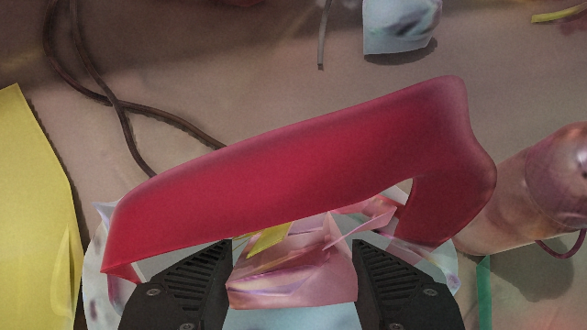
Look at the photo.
lens-to-dark brown cable seen at (140,164) distance ... 14.2 inches
lens-to-green strip seen at (482,294) distance ... 15.4 inches
lens-to-yellow strips seen at (569,10) distance ... 21.0 inches
lens-to-surface at (454,214) distance ... 9.8 inches
lens-to-surface at (189,321) distance ... 5.5 inches
lens-to-surface at (80,269) distance ... 12.2 inches
dist the dark brown cable seen at (140,164) to the yellow strips seen at (569,10) ... 20.9 inches
